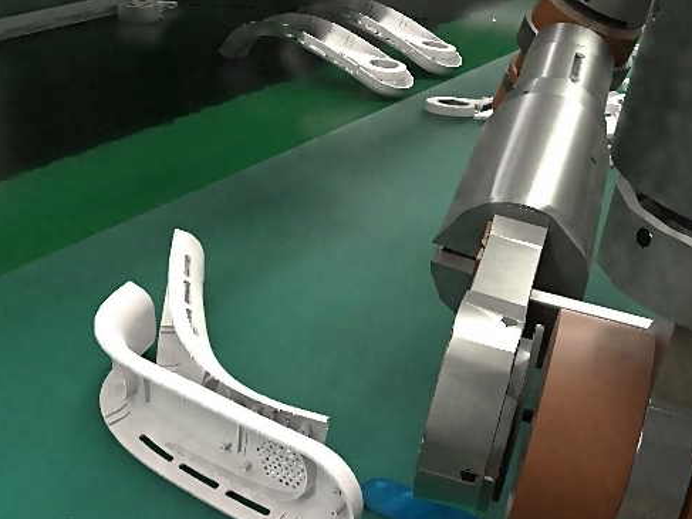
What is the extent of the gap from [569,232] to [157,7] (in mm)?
955

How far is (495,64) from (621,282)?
87.4 centimetres

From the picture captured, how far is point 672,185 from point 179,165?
2.183ft

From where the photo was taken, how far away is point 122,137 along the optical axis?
936 millimetres

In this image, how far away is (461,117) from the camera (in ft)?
3.193

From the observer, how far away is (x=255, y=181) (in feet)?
2.682

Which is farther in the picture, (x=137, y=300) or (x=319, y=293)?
(x=319, y=293)

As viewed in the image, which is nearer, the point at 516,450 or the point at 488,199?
the point at 488,199

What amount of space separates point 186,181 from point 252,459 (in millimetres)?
414

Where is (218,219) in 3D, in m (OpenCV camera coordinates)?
(-0.085, -0.026, 0.754)

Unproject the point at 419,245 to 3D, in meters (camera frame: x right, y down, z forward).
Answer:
(0.050, -0.009, 0.733)

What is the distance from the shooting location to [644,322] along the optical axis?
357 mm

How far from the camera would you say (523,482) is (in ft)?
0.986

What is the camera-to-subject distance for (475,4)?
143.2 cm

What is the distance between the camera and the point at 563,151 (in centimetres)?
42.1

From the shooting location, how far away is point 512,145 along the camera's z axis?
42.2 centimetres
